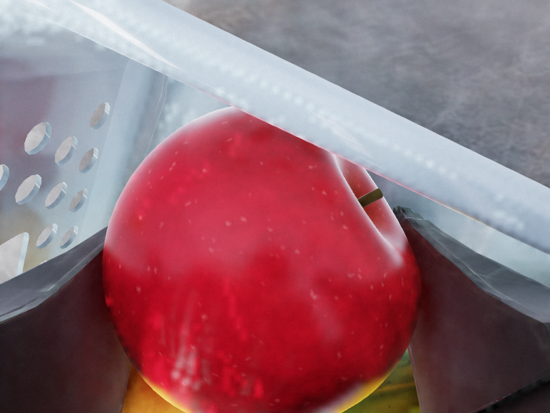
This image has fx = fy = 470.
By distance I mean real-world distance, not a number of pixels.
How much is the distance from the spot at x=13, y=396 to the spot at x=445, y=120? I get 12 cm.
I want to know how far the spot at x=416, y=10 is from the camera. Estimated at 13 cm.
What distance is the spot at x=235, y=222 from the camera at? It's roughly 8 cm from the lens.
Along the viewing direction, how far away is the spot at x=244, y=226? Approximately 8 cm.
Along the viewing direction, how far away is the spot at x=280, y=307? Depth: 8 cm.
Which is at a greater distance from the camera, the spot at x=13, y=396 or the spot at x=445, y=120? The spot at x=445, y=120 sits farther back.
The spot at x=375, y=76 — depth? The depth is 14 cm.
